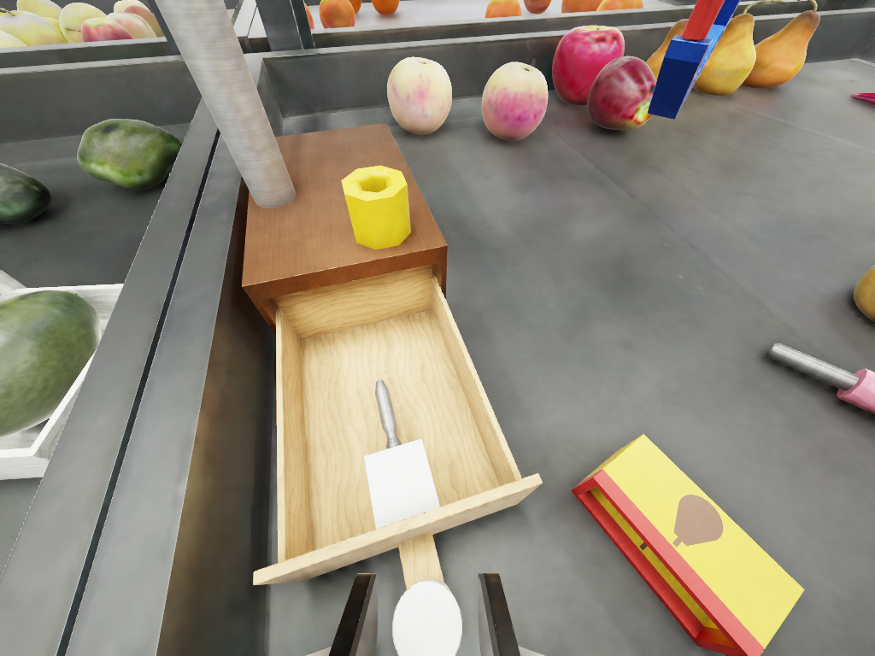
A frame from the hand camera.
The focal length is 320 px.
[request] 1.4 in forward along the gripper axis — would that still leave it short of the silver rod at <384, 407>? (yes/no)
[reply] yes
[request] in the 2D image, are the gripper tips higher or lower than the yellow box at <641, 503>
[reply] lower
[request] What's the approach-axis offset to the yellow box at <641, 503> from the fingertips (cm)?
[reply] approximately 3.9 cm
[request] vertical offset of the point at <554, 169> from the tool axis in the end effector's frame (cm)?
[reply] up: 28.8 cm
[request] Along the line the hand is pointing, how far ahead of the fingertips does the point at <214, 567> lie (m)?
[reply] approximately 0.014 m
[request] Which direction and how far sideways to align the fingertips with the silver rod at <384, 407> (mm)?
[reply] left: 25 mm
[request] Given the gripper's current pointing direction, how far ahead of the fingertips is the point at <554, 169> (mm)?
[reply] approximately 272 mm
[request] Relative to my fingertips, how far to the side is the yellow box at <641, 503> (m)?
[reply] right: 0.095 m
